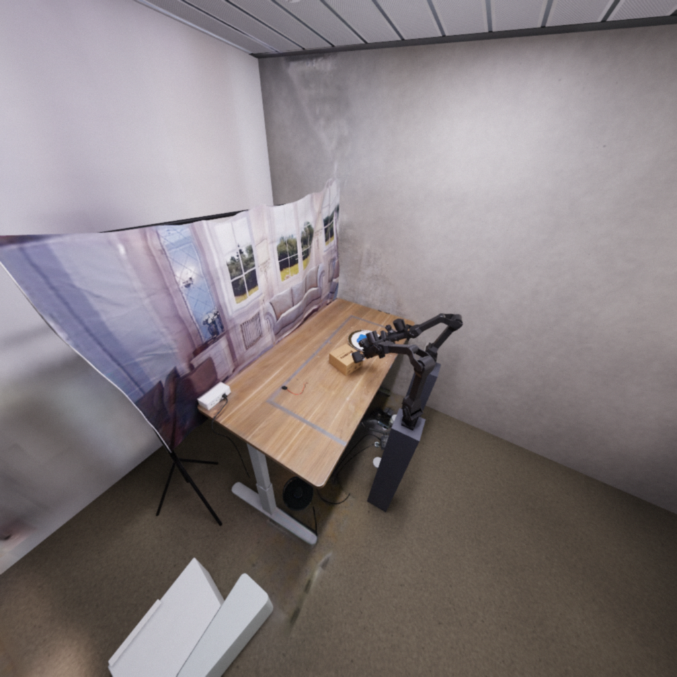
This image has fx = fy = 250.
As the crow flies, the white case near (167, 652) to the white power outlet box near (219, 391) is 102 centimetres.
The estimated depth of the point at (612, 14) from the camera is 91 centimetres.
Of the pair the brown cardboard box near (337, 361) and the white power outlet box near (219, 391), the one farther out is the brown cardboard box.
Looking through the camera, the floor fan near (293, 498) is about 166 centimetres away.
Of the point at (611, 675) and the white case near (167, 652), the camera is farther from the point at (611, 675).
From where the picture was taken, the point at (162, 236) is about 82 centimetres away.
The point at (667, 289) sits 128 centimetres from the camera.
